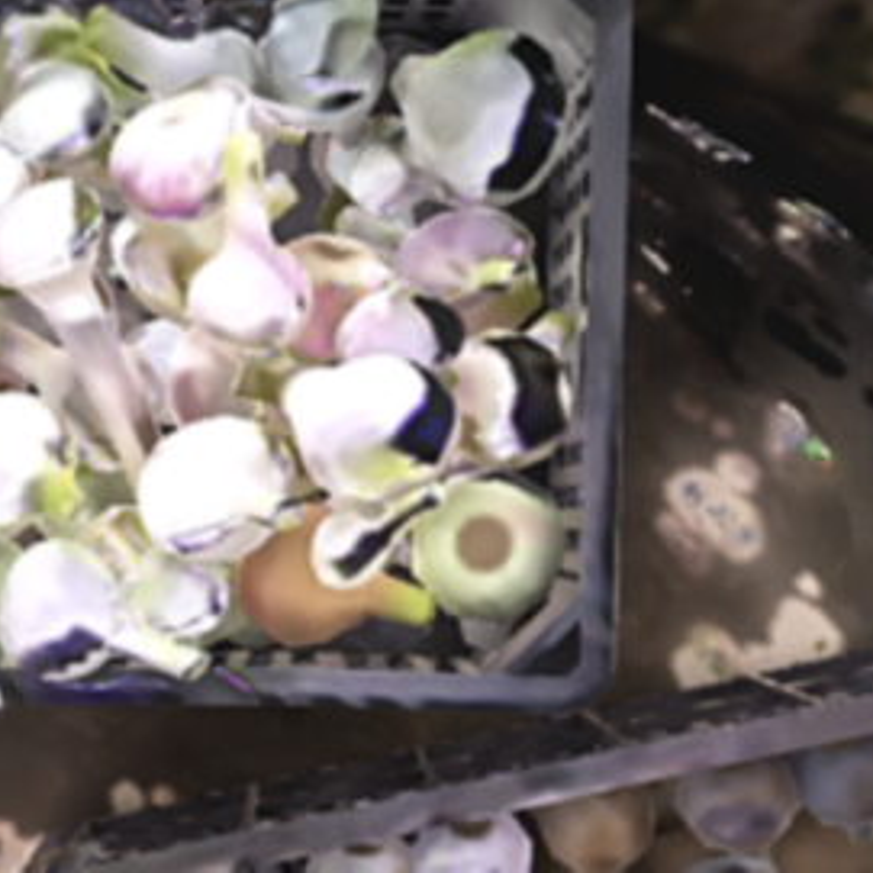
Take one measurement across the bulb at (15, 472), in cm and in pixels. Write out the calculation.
True span ≈ 5.0 cm
Endpoints: (4, 393), (23, 527)
Span in pixels = √((23 - 4)² + (527 - 393)²) = 135 px
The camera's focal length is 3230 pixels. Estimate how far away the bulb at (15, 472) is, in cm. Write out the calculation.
Distance from the camera = focal length · true span / span in pixels = 3230 · 5.0 / 135 = 119.6 cm
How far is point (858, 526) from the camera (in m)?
1.39
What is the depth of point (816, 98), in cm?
140.8
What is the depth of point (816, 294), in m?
1.40
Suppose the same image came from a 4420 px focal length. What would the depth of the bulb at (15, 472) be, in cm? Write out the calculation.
Distance from the camera = focal length · true span / span in pixels = 4420 · 5.0 / 135 = 163.7 cm
